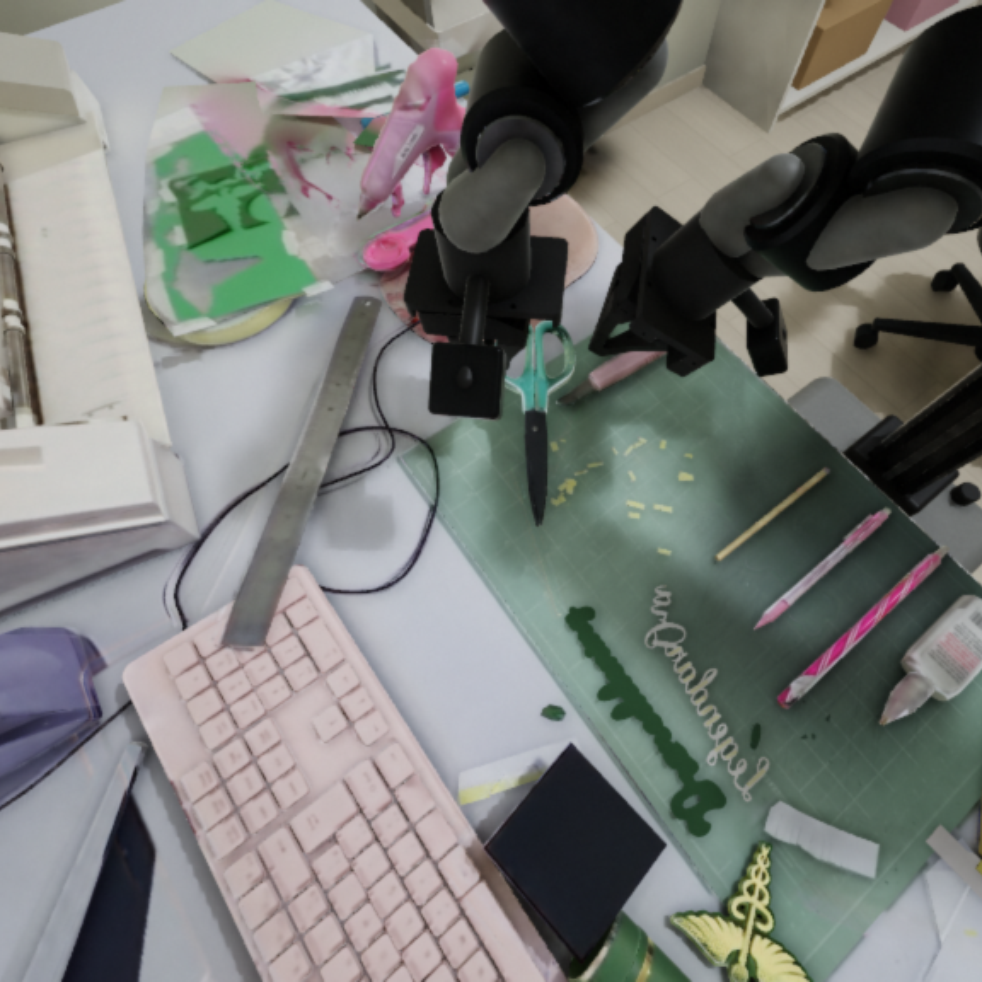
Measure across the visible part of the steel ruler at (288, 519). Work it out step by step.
Actual size ≈ 32.5 cm
Opposite edges: (239, 645), (376, 296)
Size in the image = √((376 − 239)² + (645 − 296)²) = 375 px
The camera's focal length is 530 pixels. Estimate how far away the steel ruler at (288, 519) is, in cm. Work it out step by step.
Distance from the camera = focal length × actual size ÷ size in the image = 530 × 32.5 ÷ 375 = 45.9 cm
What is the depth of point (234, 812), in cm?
32.7
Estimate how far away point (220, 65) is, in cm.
63.2
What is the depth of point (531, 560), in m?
0.414
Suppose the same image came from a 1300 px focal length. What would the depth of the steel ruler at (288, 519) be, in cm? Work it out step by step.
Distance from the camera = focal length × actual size ÷ size in the image = 1300 × 32.5 ÷ 375 = 112.7 cm
